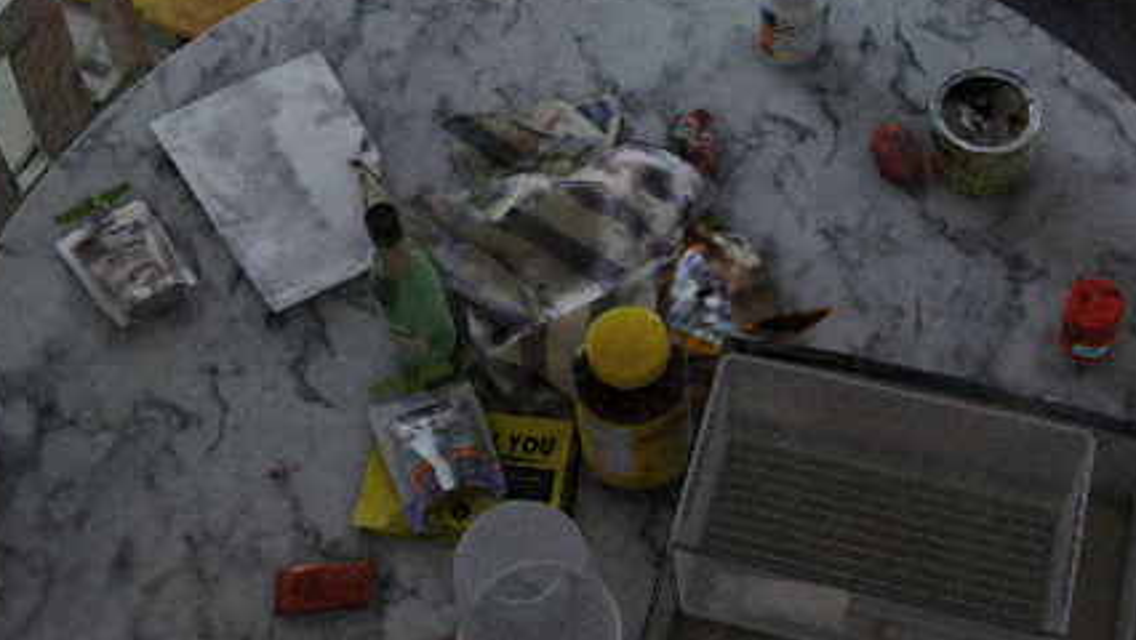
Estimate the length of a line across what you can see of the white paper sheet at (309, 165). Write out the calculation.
Actual span ≈ 14.1 cm
Edges: (213, 221), (367, 133)
Span in pixels = √((367 - 213)² + (221 - 133)²) = 177 px
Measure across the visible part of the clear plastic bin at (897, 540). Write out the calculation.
Actual span ≈ 26.9 cm
Edges: (685, 480), (1077, 567)
Span in pixels = √((1077 - 685)² + (567 - 480)²) = 402 px
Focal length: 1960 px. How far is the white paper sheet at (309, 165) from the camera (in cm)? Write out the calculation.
Distance = focal length × actual span / span in pixels = 1960 × 14.1 / 177 = 156.1 cm
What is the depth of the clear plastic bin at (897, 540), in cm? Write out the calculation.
Distance = focal length × actual span / span in pixels = 1960 × 26.9 / 402 = 131.2 cm
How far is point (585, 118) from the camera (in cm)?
158.1
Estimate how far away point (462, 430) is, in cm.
142.9
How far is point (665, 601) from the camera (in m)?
1.320
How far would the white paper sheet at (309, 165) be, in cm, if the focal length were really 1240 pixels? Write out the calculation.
Distance = focal length × actual span / span in pixels = 1240 × 14.1 / 177 = 98.8 cm
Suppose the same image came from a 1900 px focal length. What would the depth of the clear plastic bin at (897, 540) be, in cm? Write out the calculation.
Distance = focal length × actual span / span in pixels = 1900 × 26.9 / 402 = 127.1 cm
